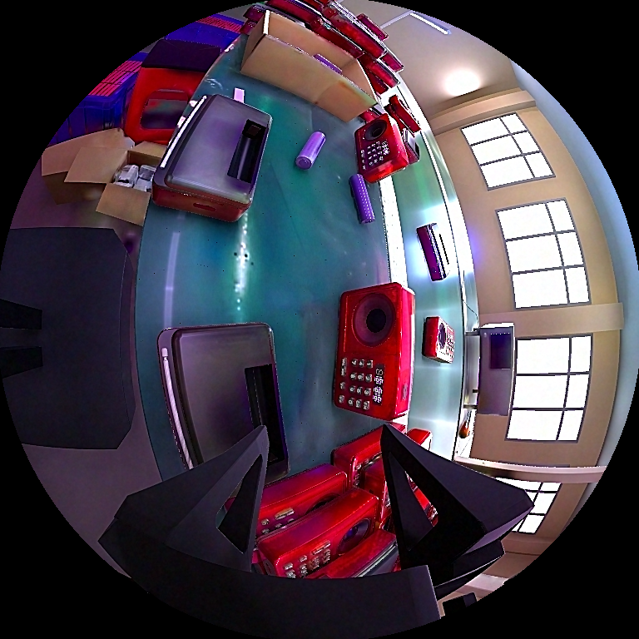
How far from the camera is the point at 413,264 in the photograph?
1.184 feet

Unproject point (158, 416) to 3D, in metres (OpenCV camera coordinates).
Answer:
(-0.104, 0.063, 0.108)

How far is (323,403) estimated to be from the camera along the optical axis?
200 mm

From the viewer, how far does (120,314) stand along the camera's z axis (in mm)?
414

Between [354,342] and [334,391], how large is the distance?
53 mm

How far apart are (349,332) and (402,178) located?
39.0 centimetres

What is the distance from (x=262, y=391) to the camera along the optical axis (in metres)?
0.144

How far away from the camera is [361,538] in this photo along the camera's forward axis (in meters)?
0.140

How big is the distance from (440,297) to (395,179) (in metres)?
0.271

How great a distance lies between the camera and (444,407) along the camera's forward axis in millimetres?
456

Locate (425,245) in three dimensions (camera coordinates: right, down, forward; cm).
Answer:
(20.6, -14.3, 38.3)

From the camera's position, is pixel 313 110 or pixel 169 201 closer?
pixel 169 201

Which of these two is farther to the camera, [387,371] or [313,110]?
[313,110]

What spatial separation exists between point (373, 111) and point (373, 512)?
0.582m

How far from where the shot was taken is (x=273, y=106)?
6.94 inches

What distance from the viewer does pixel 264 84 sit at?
16.6cm

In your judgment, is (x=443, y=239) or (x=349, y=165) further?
(x=443, y=239)
